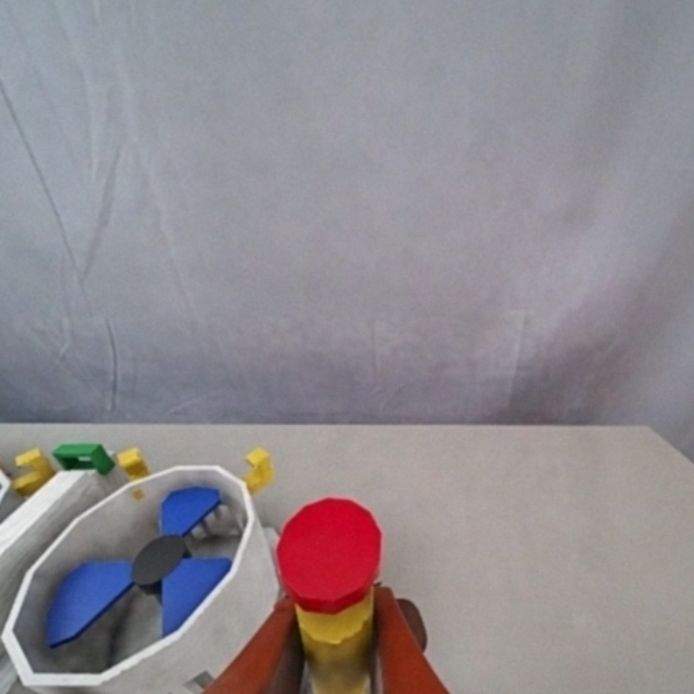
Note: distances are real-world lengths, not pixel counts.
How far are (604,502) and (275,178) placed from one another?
506 mm

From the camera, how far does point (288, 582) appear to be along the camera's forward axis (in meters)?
0.06

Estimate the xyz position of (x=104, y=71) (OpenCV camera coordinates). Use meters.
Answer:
(-0.232, -0.264, 0.326)

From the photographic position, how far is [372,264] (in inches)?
14.94

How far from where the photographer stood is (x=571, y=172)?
0.32m

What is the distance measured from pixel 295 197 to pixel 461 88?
0.20 meters

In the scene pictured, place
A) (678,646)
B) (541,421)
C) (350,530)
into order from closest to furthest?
(350,530)
(678,646)
(541,421)

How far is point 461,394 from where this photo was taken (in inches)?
17.87

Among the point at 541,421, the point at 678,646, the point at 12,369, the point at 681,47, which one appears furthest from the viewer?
the point at 12,369

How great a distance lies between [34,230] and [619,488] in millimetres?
760

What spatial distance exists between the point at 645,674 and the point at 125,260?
2.097ft

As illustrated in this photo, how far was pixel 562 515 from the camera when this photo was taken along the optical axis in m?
0.27

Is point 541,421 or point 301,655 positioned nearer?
point 301,655

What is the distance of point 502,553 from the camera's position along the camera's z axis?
238 mm

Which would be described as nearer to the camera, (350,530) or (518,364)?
(350,530)

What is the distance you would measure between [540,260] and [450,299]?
0.12 meters

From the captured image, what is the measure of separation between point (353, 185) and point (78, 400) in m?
0.57

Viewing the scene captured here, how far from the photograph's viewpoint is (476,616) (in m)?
0.20

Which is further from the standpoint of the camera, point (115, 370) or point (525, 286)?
point (115, 370)

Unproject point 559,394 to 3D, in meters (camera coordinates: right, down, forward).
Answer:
(0.348, 0.080, 0.436)

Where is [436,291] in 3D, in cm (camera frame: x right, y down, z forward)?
(12.5, -7.0, 38.7)

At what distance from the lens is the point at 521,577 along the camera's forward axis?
22.1cm

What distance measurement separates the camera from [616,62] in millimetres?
281
